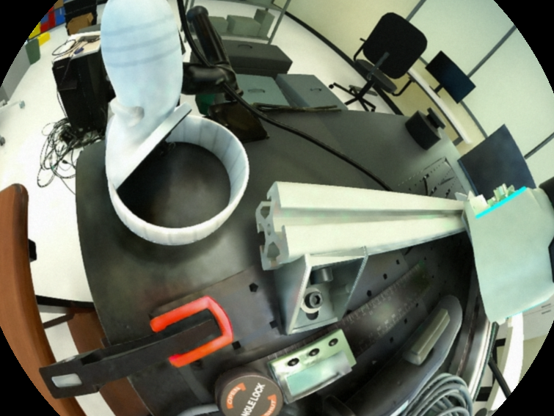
In this picture, how far from the camera is point 376,213? Use centimeters.

13.7

what's the real distance the black stepped cylinder @ 423,133 to point 199,233
Use centimeters.

43.6

distance camera the black stepped cylinder @ 423,133
Use centimeters.

32.7

Identify whichever of point 371,166 and point 487,241 lies farther from the camera.

point 371,166

